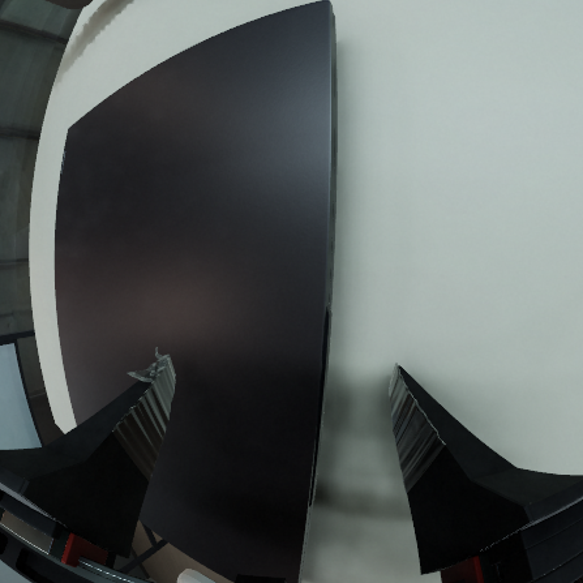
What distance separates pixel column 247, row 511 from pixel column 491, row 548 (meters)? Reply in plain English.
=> The straight-line distance between pixel column 247, row 511 and pixel column 491, row 548 is 0.124 m.
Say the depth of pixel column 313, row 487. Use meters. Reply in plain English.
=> The camera's distance to pixel column 313, row 487 comes out to 0.107 m.
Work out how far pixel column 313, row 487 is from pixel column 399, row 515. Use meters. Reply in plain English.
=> The 3D distance between pixel column 313, row 487 and pixel column 399, row 515 comes to 0.055 m.
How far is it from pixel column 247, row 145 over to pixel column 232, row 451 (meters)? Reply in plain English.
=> The estimated distance from pixel column 232, row 451 to pixel column 247, row 145 is 0.133 m.
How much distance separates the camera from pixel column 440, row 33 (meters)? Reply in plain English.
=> Seen from the camera, pixel column 440, row 33 lies at a depth of 0.084 m.
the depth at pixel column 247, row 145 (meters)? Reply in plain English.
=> From the viewpoint of this photo, pixel column 247, row 145 is 0.104 m away.
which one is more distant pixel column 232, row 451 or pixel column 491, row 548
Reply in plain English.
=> Comparing pixel column 491, row 548 and pixel column 232, row 451, the more distant object is pixel column 232, row 451.
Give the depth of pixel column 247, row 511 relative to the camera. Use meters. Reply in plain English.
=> The camera is separated from pixel column 247, row 511 by 0.125 m.
